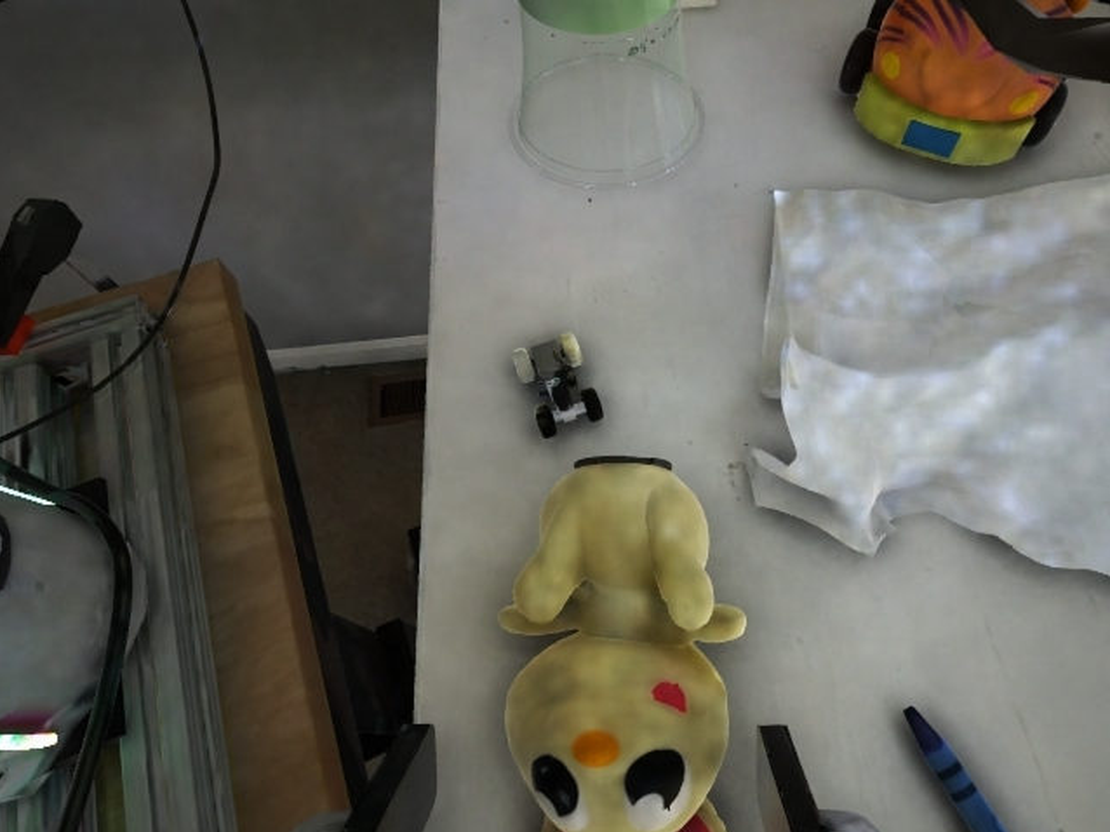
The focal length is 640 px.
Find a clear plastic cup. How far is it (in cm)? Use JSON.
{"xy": [601, 93], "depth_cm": 26.2}
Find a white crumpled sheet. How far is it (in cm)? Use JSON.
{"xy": [940, 335], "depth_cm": 24.7}
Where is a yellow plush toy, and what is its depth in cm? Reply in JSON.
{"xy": [620, 570], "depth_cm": 16.8}
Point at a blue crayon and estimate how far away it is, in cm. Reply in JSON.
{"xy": [917, 723], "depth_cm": 18.7}
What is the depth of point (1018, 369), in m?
0.229
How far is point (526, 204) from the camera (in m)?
0.292
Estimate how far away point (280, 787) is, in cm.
38.5
